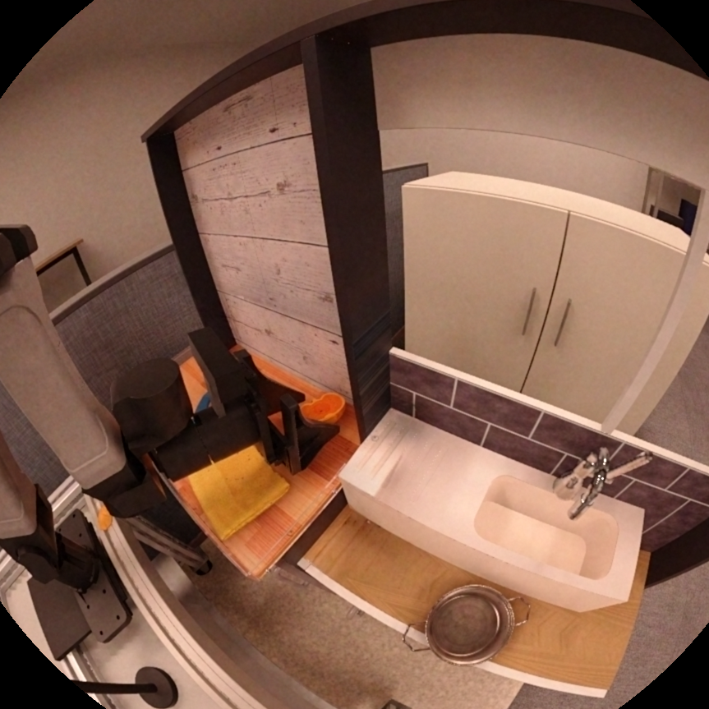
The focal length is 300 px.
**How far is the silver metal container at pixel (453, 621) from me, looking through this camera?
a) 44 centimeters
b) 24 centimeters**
b)

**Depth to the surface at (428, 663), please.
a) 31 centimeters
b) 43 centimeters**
b)

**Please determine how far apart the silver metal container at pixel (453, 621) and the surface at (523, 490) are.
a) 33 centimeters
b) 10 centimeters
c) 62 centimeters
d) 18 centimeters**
d)

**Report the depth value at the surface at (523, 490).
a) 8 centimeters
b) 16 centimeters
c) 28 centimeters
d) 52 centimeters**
c)

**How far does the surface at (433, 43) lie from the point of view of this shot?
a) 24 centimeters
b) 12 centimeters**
b)

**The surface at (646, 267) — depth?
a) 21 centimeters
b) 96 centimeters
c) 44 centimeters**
c)

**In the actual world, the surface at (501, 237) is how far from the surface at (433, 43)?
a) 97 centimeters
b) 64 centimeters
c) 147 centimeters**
b)

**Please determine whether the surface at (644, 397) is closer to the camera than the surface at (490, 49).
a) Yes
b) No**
b)

